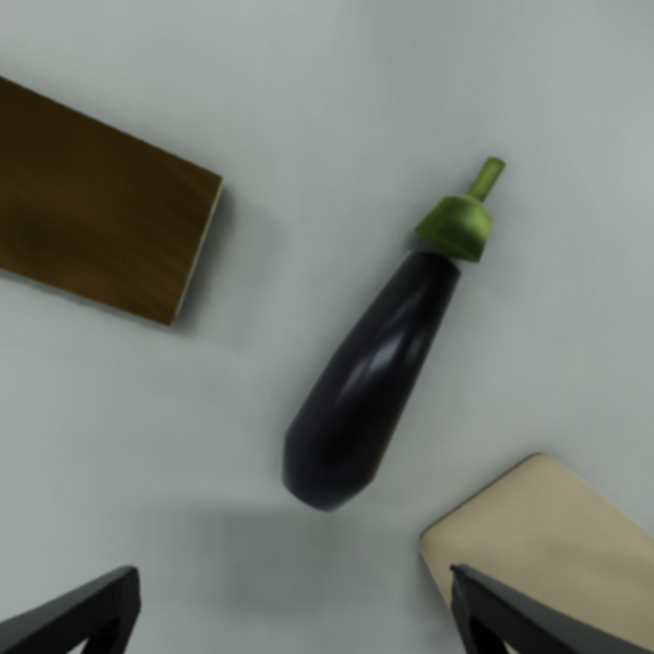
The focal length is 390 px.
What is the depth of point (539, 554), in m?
0.194
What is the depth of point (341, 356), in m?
0.174
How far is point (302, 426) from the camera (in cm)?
17.5
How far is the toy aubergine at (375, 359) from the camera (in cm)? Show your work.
Real span ≈ 14.6 cm
Edges: (306, 503), (454, 196)
Span in pixels = √((454 - 306)² + (503 - 196)²) = 341 px
Distance = focal length · real span / span in pixels = 390 · 14.6 / 341 = 16.7 cm
